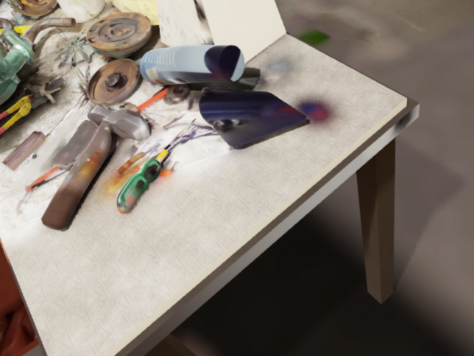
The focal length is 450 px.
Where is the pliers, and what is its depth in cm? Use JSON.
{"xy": [27, 105], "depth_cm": 83.7}
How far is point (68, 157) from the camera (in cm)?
72.7
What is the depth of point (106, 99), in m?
0.805
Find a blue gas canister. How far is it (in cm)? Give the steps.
Location: (175, 63)
Opposite edges: (191, 45), (193, 82)
Size in pixels = sqrt((193 - 191)**2 + (82 - 45)**2) = 37 px
Real size ~ 5.7 cm
Distance = focal length * real size / size in pixels = 450 * 5.7 / 37 = 69.3 cm
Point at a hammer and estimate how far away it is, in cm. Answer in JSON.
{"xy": [79, 175], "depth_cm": 66.1}
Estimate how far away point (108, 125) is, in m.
0.718
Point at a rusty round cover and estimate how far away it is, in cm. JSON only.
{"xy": [121, 85], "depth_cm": 81.1}
